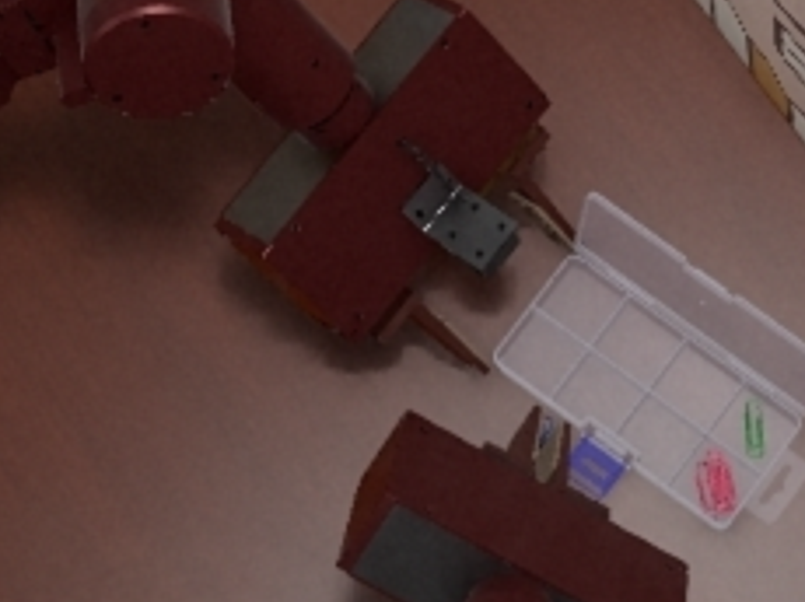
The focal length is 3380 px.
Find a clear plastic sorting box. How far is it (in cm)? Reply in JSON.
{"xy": [624, 348], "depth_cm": 158.4}
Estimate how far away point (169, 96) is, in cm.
133.4
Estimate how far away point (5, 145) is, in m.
1.61
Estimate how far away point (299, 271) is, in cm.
146.7
